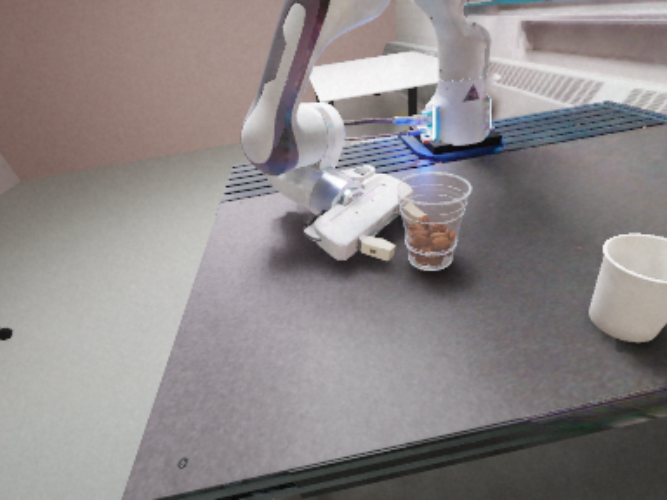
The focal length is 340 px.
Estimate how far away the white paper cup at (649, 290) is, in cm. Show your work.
True size ≈ 11.2 cm
Edge pixels: (638, 341), (661, 238)
Size in pixels = √((661 − 638)² + (341 − 238)²) = 106 px
Distance = focal length × true size ÷ size in pixels = 340 × 11.2 ÷ 106 = 35.9 cm
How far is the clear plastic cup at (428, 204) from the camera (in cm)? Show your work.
True size ≈ 14.1 cm
Edge pixels: (412, 265), (438, 171)
Size in pixels = √((438 − 412)² + (265 − 171)²) = 98 px
Distance = focal length × true size ÷ size in pixels = 340 × 14.1 ÷ 98 = 48.9 cm
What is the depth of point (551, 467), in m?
0.949
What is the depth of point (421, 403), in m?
0.340
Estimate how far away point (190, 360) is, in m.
0.421
